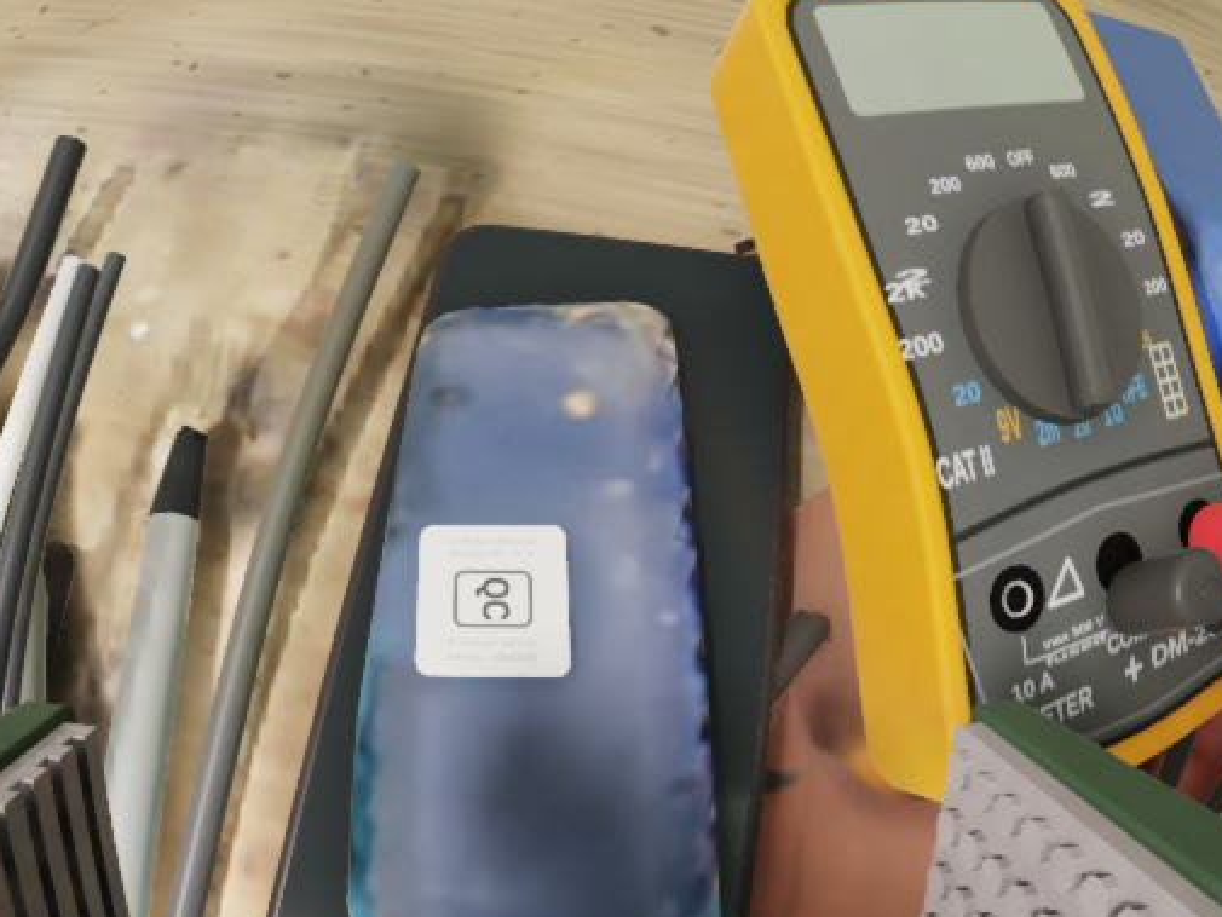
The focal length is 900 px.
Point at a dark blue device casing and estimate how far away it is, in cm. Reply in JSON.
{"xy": [555, 857], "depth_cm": 12.2}
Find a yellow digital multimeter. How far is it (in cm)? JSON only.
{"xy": [889, 134], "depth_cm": 13.1}
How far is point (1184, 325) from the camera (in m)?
0.129
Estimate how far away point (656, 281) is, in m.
0.188
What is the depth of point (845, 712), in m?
0.151
